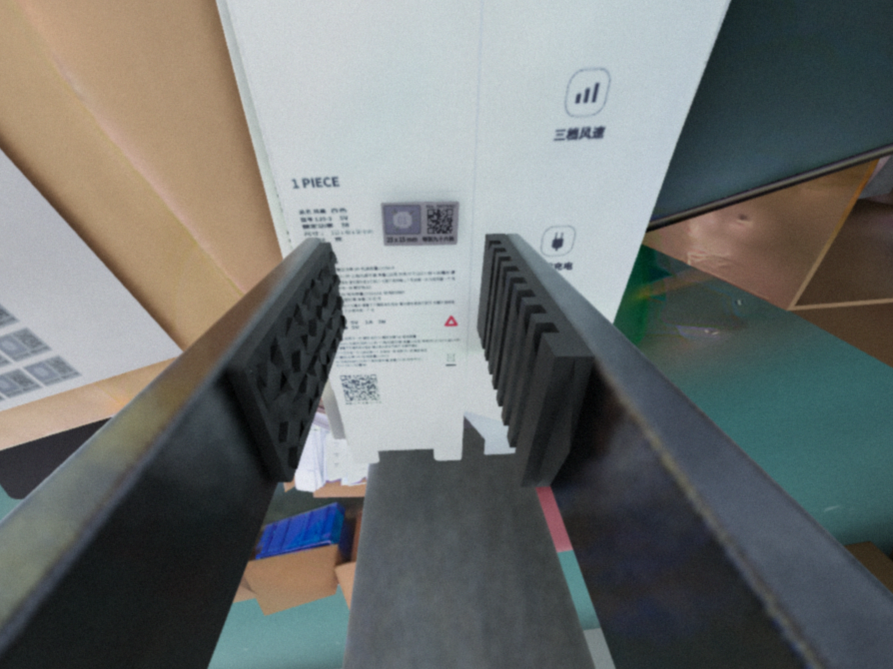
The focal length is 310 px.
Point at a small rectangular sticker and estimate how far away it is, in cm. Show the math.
Position in the image: (443, 232)
Edges: (382, 224), (458, 223)
Size in pixels = √((458 − 382)² + (224 − 223)²) = 76 px
True size ≈ 2.5 cm
Distance = focal length × true size / size in pixels = 310 × 2.5 / 76 = 10.2 cm
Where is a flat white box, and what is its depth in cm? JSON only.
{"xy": [266, 166], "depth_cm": 10.6}
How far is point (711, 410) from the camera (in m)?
1.230
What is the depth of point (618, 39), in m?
0.080
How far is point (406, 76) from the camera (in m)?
0.084
